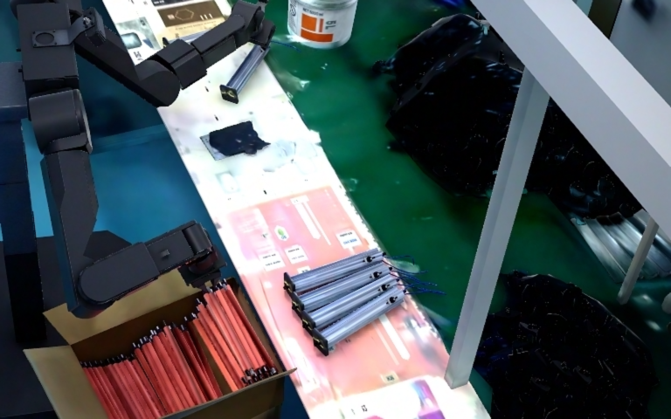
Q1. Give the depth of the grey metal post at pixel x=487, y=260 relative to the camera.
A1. 235 cm.

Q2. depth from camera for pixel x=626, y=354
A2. 273 cm.

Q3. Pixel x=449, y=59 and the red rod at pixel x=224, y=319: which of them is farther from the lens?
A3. Pixel x=449, y=59.

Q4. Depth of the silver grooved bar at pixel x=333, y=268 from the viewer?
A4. 283 cm.

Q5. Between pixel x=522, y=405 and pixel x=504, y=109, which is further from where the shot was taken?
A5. Pixel x=504, y=109.

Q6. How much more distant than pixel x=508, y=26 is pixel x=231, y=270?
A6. 202 cm.

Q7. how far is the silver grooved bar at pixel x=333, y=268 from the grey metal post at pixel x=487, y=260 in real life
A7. 57 cm.

